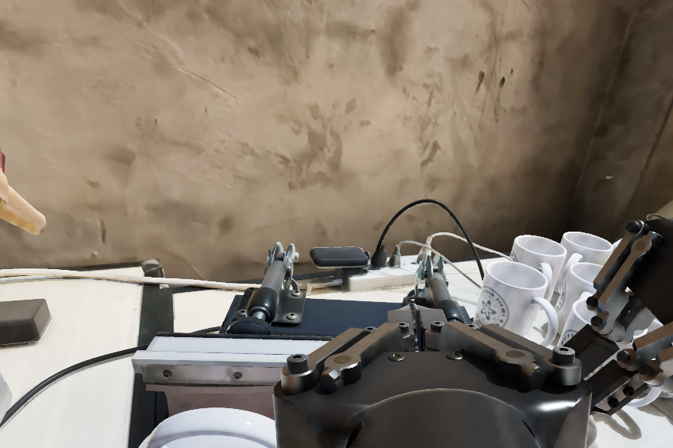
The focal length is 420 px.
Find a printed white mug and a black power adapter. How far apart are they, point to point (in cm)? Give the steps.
Printed white mug: at (507, 289), depth ≈ 54.0 cm
Black power adapter: at (339, 261), depth ≈ 64.2 cm
Offset across the image ≈ 23.5 cm
Depth offset = 64.2 - 54.0 = 10.2 cm
Straight-line distance = √(offset across the image² + depth offset²) = √(23.5² + 10.2²) = 25.6 cm
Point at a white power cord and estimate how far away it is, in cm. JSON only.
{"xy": [232, 286], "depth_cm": 62.6}
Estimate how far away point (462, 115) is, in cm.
84.9
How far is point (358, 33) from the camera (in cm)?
68.6
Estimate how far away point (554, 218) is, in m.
1.120
